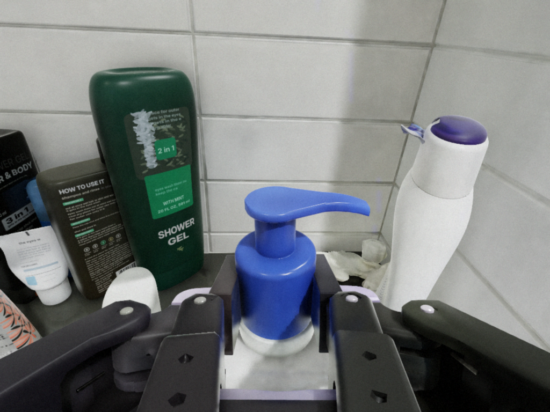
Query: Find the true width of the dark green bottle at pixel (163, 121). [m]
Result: 0.080 m
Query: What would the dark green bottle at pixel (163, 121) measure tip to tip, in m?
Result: 0.199 m
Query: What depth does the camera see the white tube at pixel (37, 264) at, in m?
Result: 0.299 m
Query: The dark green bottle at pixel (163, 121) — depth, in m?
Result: 0.254 m
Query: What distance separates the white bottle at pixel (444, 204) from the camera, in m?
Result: 0.153 m
